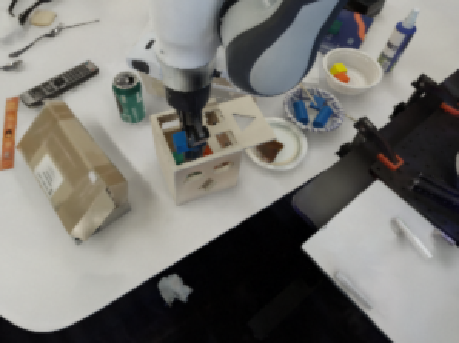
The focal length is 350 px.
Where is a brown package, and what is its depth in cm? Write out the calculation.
Location: (70, 166)
Opposite edges: (35, 117), (109, 224)
Size in the image = sqrt((109 - 35)**2 + (224 - 117)**2) = 130 px
True size ~ 27.3 cm
Distance from the camera = focal length * true size / size in the image = 350 * 27.3 / 130 = 73.5 cm
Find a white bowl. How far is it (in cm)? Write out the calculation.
Location: (356, 63)
Opposite edges: (326, 81), (372, 58)
Size in the image = sqrt((372 - 326)**2 + (81 - 58)**2) = 51 px
True size ~ 14.1 cm
Distance from the camera = focal length * true size / size in the image = 350 * 14.1 / 51 = 96.8 cm
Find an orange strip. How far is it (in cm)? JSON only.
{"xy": [10, 116], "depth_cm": 85.2}
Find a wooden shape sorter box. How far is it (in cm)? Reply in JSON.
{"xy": [187, 189], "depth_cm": 69.5}
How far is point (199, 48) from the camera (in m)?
0.45
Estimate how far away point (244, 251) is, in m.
1.45
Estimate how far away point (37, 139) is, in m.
0.72
